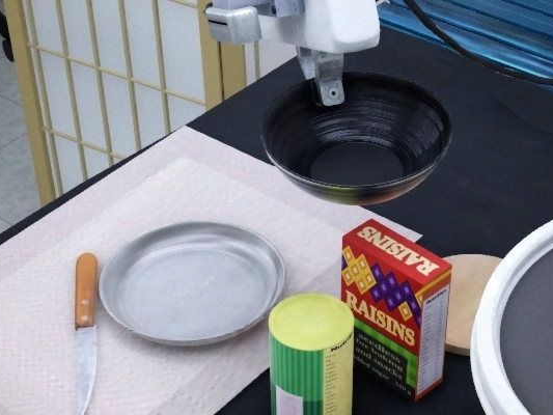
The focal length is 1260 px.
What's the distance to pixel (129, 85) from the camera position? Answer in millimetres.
2001 mm

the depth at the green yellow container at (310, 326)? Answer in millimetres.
945 mm

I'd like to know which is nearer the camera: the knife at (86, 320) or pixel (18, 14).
The knife at (86, 320)

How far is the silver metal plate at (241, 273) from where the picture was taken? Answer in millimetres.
1146 mm

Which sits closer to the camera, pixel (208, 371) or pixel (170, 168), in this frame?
Pixel (208, 371)

